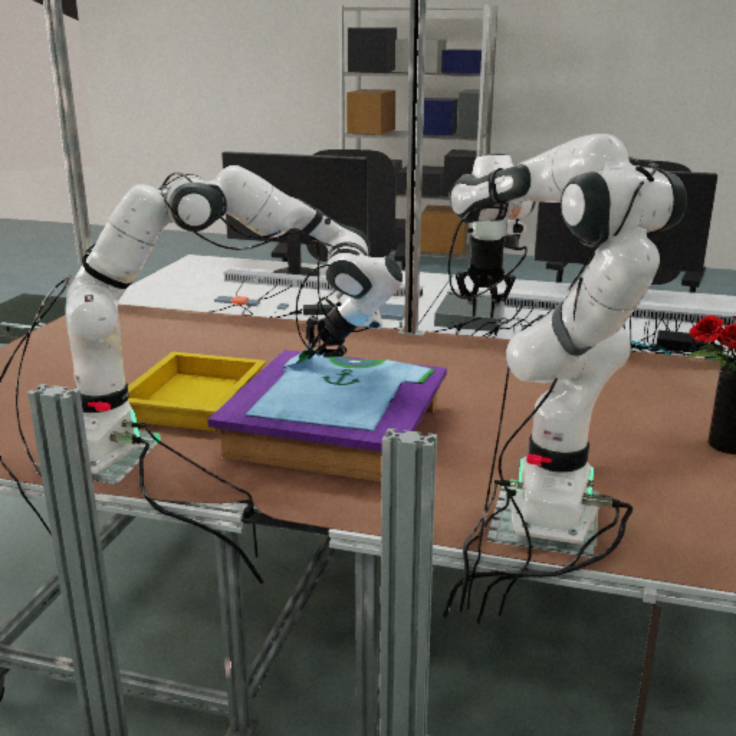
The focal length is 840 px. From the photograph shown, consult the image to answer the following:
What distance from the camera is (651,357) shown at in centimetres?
257.9

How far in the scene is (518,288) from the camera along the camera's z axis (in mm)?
3288

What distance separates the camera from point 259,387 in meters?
2.091

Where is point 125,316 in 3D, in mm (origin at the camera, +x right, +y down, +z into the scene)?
(-842, -177, 2927)

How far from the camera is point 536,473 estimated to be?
5.497 feet

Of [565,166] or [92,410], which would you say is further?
[92,410]

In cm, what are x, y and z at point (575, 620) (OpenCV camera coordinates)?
(63.6, 77.2, 257.8)

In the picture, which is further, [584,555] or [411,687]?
[584,555]

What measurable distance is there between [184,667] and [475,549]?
3.798 feet

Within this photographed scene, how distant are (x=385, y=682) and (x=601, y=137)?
3.350ft

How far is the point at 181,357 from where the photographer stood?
2.417 meters

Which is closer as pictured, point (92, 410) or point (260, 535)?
point (92, 410)

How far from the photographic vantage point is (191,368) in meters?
2.423

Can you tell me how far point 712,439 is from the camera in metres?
2.021

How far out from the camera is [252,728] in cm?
206.8

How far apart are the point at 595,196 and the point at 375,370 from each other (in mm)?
940

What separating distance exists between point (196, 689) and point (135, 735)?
252 millimetres
